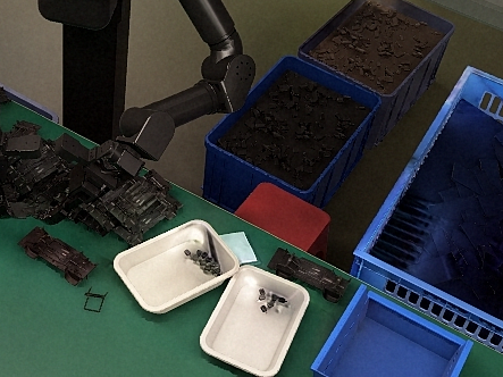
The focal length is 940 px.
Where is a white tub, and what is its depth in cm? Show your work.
Position in the image: (153, 262)
Opposite edges: (161, 234), (193, 298)
Size in the image = √((193 − 161)² + (298 − 234)²) = 72 px
True size ≈ 17.9 cm
Distance from the camera = focal length × true size ÷ size in the image = 940 × 17.9 ÷ 72 = 233.7 cm
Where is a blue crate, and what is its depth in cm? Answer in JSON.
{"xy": [467, 89], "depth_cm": 286.4}
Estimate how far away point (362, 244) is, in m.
2.284
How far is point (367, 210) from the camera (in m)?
3.493
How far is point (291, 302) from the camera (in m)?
2.241
